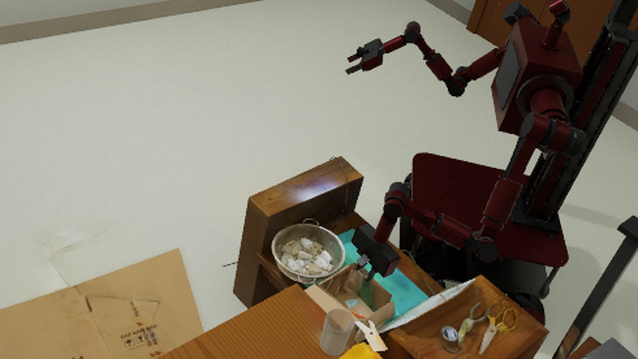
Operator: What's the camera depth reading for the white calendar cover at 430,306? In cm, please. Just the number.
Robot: 203
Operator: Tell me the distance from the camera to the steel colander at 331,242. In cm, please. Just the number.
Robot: 236
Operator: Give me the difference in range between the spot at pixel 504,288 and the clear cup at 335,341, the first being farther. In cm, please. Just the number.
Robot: 83
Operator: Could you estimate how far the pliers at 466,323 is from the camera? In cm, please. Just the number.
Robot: 202
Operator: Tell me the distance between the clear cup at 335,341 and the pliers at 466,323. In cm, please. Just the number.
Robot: 44
